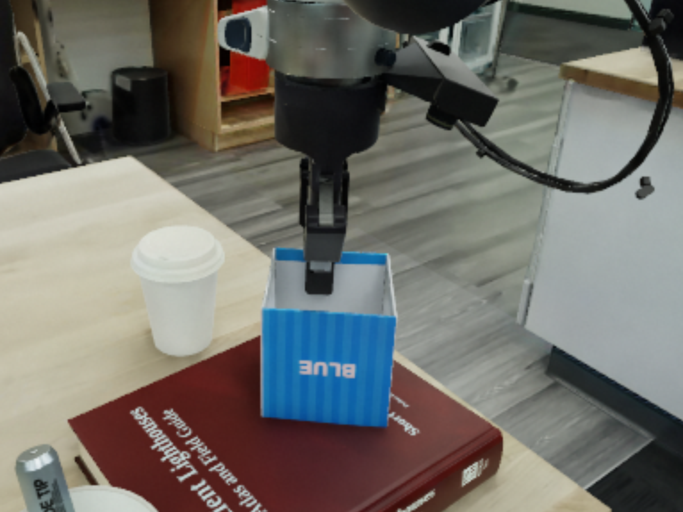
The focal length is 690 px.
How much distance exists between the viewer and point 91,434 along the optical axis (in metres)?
0.477

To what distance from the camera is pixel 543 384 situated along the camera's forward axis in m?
2.019

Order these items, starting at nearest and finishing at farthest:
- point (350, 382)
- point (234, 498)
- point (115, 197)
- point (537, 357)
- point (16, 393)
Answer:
point (234, 498)
point (350, 382)
point (16, 393)
point (115, 197)
point (537, 357)

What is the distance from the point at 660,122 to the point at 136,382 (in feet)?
1.459

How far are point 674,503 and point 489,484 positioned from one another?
1.384 m

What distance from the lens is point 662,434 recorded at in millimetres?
1825

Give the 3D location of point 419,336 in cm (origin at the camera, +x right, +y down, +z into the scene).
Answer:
(23.5, 24.4, 218.0)

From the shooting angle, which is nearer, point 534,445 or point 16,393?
point 16,393

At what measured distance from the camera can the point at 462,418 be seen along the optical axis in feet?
1.702

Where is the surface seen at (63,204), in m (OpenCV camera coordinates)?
(-0.373, -0.069, 0.882)

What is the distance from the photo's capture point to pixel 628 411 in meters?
1.880

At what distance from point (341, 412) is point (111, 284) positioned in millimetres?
339

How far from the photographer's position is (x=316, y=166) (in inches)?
18.28

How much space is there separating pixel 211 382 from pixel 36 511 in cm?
21.9

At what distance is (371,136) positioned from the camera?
472 mm

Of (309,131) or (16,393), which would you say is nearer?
(309,131)

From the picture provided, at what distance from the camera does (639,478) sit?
174.0cm

